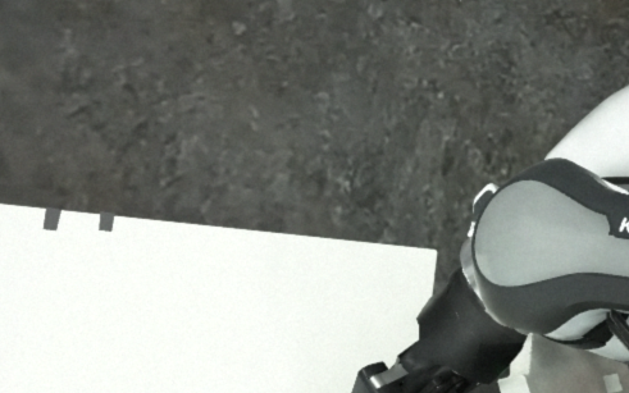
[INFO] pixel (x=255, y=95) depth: 2.2 meters.
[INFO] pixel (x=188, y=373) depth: 1.2 meters.
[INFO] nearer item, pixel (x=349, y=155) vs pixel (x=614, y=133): Pixel (x=614, y=133).
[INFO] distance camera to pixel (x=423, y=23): 2.3 meters.
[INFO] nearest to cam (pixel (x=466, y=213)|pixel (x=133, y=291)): Pixel (x=133, y=291).
